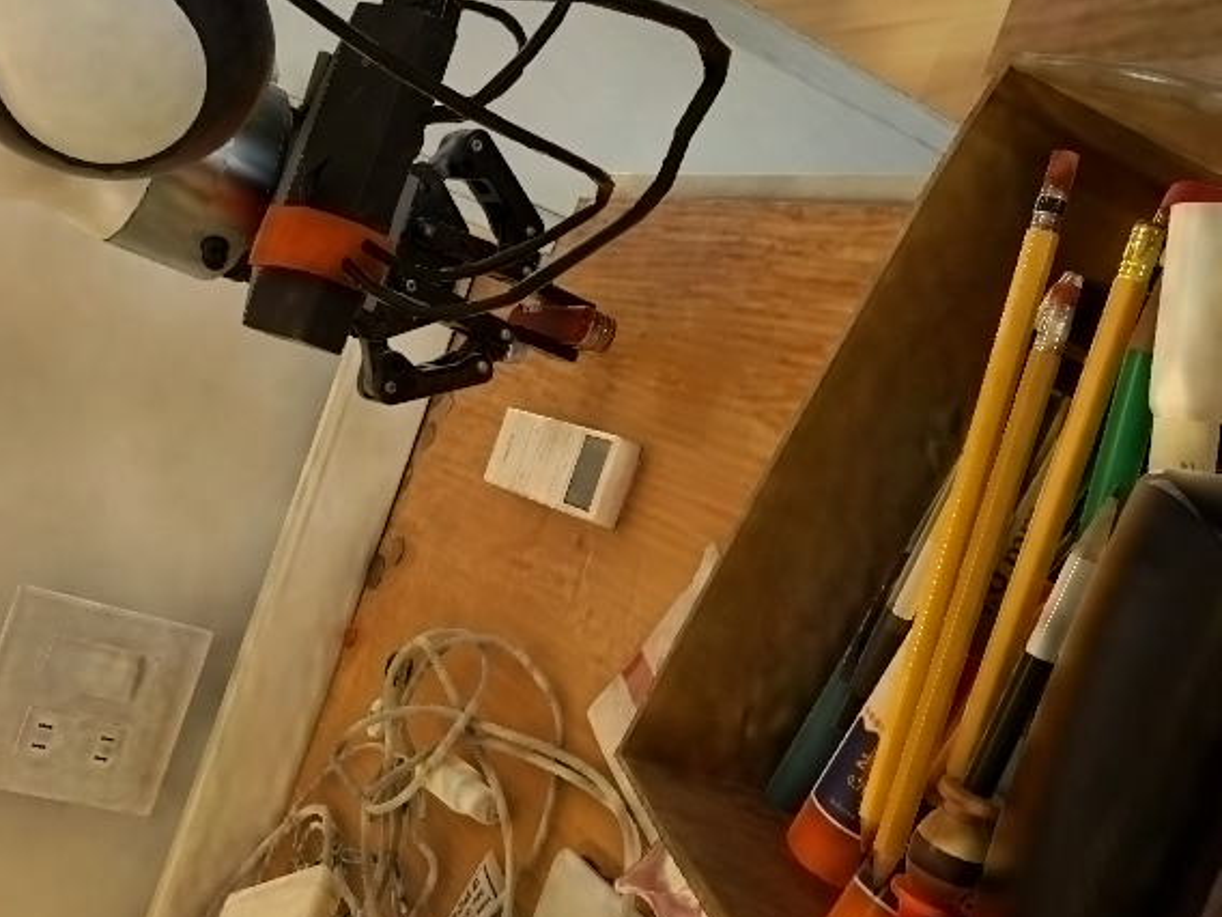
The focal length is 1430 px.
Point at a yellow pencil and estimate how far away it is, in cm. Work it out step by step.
Pixel: (1020, 446)
Opposite edges: (873, 896), (1068, 282)
Apparent size = sqrt((1068 - 873)**2 + (896 - 282)**2) = 644 px
Real size ~ 15.8 cm
Distance = focal length * real size / apparent size = 1430 * 15.8 / 644 = 35.1 cm
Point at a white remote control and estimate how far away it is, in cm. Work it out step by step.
Pixel: (551, 459)
Opposite edges: (549, 505), (576, 426)
Apparent size = sqrt((576 - 549)**2 + (505 - 426)**2) = 83 px
Real size ~ 4.1 cm
Distance = focal length * real size / apparent size = 1430 * 4.1 / 83 = 70.6 cm
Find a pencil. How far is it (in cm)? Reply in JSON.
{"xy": [951, 855], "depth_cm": 33.5}
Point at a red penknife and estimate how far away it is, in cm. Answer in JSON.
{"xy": [579, 336], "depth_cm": 67.0}
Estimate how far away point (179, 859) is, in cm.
90.8
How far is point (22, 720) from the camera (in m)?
0.86
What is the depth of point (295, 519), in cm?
89.5
